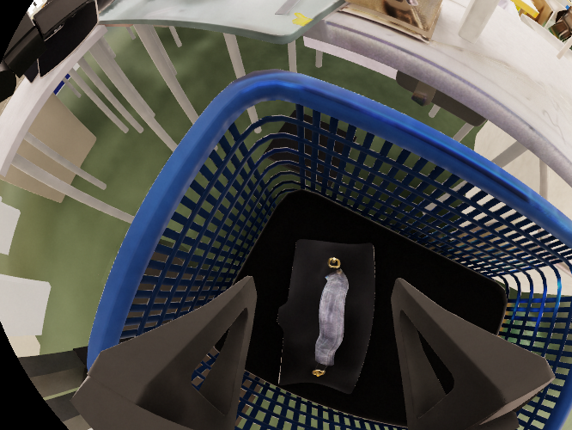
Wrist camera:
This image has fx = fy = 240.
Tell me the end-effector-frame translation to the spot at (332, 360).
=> 1.1 centimetres to the right, 22.7 centimetres down and 8.1 centimetres forward in the gripper frame.
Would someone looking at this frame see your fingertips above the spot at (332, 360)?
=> Yep.
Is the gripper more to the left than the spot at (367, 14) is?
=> Yep.
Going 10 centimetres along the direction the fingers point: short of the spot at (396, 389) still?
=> Nope.
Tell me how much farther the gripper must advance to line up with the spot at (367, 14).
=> Estimated 30.5 centimetres.
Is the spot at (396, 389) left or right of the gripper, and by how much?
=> Roughly 12.0 centimetres to the right for the spot at (396, 389).
